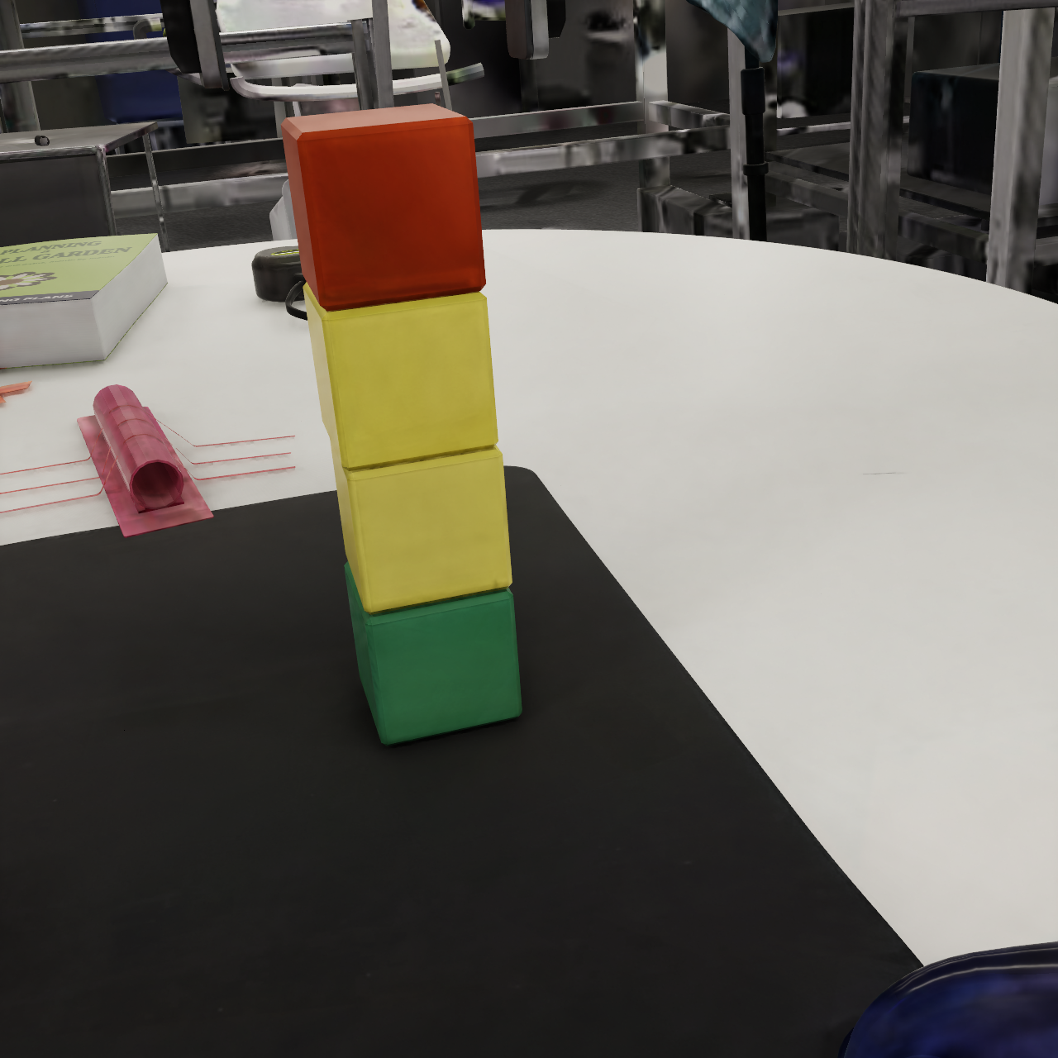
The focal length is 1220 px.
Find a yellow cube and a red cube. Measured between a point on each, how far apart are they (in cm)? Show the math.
Yellow cube: pixel (449, 517), depth ≈ 38.7 cm
Red cube: pixel (380, 175), depth ≈ 34.2 cm
Difference across the image ≈ 9.7 cm
Depth difference = 38.7 - 34.2 = 4.5 cm
Total distance = √(difference across the image² + depth difference²) = √(9.7² + 4.5²) = 10.7 cm
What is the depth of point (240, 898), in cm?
35.1
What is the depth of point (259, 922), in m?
0.342
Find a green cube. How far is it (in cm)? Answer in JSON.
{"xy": [463, 677], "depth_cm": 41.0}
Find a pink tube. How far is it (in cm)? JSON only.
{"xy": [127, 446], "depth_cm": 63.7}
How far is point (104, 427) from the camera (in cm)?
68.9
